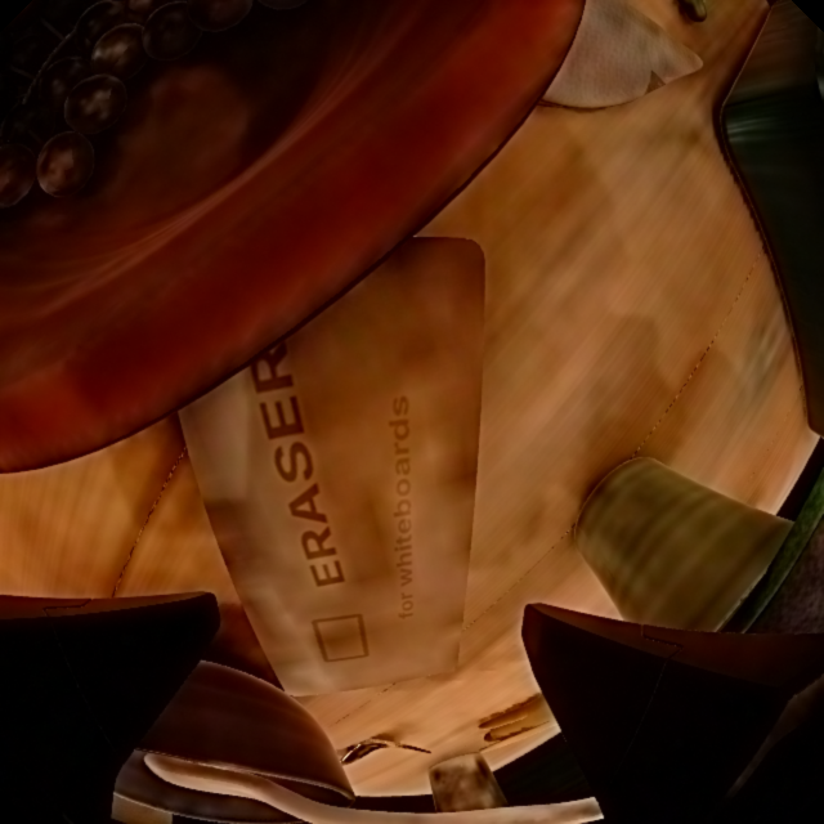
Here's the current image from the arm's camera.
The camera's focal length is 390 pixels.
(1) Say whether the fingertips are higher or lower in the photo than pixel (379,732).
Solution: The fingertips are higher in the photo.
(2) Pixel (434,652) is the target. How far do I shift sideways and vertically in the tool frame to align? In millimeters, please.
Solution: Move the gripper 19 mm right and 22 mm down.
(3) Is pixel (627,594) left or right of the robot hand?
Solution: I'd say right.
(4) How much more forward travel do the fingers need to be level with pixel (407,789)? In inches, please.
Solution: 7.0 in in the pointing direction.
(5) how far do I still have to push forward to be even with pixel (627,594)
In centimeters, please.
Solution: 2.8 cm or so.
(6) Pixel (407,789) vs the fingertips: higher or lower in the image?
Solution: In the image, pixel (407,789) appears lower than the fingertips.
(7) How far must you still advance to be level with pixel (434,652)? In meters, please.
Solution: Around 0.015 m to go.
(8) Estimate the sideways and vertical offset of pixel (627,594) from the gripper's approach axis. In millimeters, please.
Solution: The in-plane displacement from the gripper axis to pixel (627,594) amounts to 91 mm right and 16 mm down.
